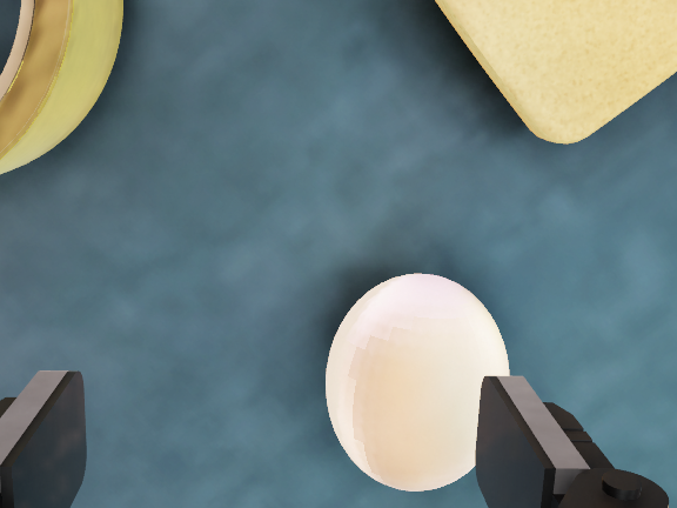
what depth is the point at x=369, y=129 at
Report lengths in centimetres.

22.9

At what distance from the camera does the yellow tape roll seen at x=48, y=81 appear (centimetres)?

17.0

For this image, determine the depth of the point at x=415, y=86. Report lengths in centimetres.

22.7

